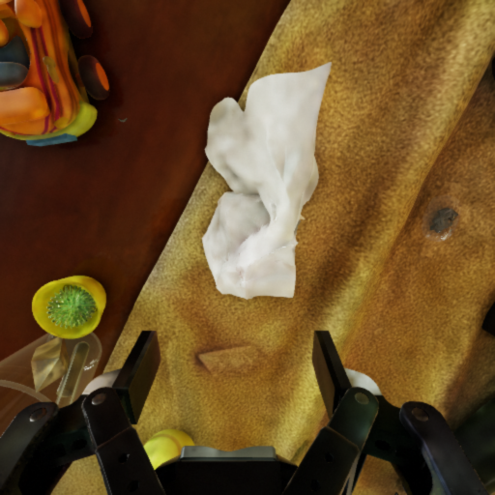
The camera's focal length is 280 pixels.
Calculate the end-effector-frame translation, excluding approach, that aligns the gripper with the white napkin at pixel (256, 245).
A. right: 14 mm and up: 22 mm
B. right: 14 mm and down: 22 mm
Answer: A
The spot at pixel (126, 78) right of the gripper?
A. No
B. Yes
Answer: A
What's the left-right and up-down distance between where the gripper is pointing and the spot at pixel (119, 364)?
A. right: 132 mm and up: 125 mm
B. right: 132 mm and down: 125 mm
C. left: 132 mm and down: 125 mm
D. left: 132 mm and up: 125 mm
Answer: C
Say whether the spot at pixel (260, 304) is less than 60 mm from the pincer tips.
A. No
B. Yes
Answer: A
